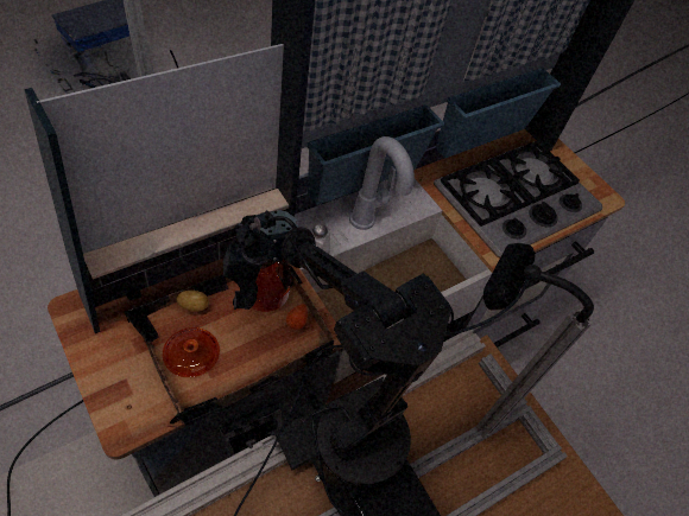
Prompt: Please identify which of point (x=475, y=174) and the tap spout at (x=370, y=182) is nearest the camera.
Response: tap spout at (x=370, y=182)

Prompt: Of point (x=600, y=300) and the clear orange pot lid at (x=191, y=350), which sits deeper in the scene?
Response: point (x=600, y=300)

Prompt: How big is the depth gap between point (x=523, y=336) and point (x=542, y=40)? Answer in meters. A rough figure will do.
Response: 0.6

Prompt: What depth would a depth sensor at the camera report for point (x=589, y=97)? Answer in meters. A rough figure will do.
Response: 2.4

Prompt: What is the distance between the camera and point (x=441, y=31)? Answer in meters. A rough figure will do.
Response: 0.9

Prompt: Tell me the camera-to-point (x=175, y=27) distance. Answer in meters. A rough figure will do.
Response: 2.3

